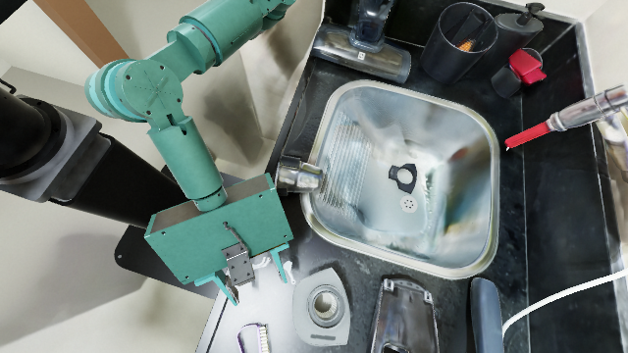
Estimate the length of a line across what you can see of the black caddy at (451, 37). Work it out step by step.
Real size ≈ 13.3 cm
Edges: (436, 22), (476, 61)
Size in the image = √((476 − 436)² + (61 − 22)²) = 56 px
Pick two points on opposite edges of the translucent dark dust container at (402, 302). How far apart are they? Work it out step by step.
Real size ≈ 10.3 cm
Edges: (374, 315), (435, 315)
Size in the image = 435 − 374 = 61 px
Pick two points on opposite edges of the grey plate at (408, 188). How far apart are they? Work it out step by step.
Real size ≈ 8.5 cm
Edges: (390, 178), (417, 178)
Size in the image = 417 − 390 = 27 px
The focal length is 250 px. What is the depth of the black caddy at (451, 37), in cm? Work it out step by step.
Depth = focal length × real size / size in the image = 250 × 13.3 / 56 = 59.4 cm
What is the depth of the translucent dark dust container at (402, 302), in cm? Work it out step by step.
Depth = focal length × real size / size in the image = 250 × 10.3 / 61 = 42.2 cm
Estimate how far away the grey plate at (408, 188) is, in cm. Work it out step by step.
Depth = focal length × real size / size in the image = 250 × 8.5 / 27 = 78.7 cm
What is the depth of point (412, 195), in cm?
77.0
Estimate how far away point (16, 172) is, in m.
0.35
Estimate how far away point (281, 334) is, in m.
0.45
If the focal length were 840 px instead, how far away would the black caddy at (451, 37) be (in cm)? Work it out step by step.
Depth = focal length × real size / size in the image = 840 × 13.3 / 56 = 199.5 cm
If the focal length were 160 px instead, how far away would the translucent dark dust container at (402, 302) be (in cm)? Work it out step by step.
Depth = focal length × real size / size in the image = 160 × 10.3 / 61 = 27.0 cm
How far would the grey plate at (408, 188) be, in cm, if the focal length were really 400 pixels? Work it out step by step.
Depth = focal length × real size / size in the image = 400 × 8.5 / 27 = 125.9 cm
